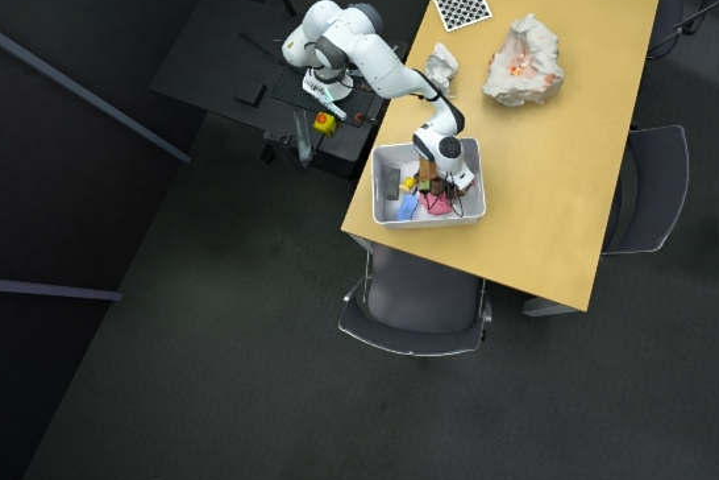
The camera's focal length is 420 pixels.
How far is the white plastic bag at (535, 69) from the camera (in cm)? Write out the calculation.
True span ≈ 29.8 cm
Opposite edges: (499, 49), (562, 84)
Apparent span = sqrt((562 - 499)^2 + (84 - 49)^2) = 72 px
Distance from the camera = focal length * true span / apparent span = 420 * 29.8 / 72 = 173.8 cm
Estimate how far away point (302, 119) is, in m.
1.323
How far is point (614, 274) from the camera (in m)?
2.377
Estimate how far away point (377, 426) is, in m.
2.307
